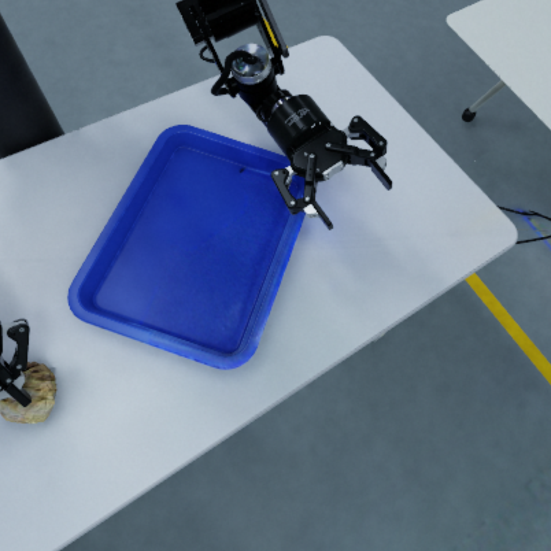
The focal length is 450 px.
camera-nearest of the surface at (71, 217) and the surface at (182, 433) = the surface at (182, 433)
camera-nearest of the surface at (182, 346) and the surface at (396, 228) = the surface at (182, 346)
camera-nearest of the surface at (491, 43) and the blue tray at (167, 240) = the blue tray at (167, 240)
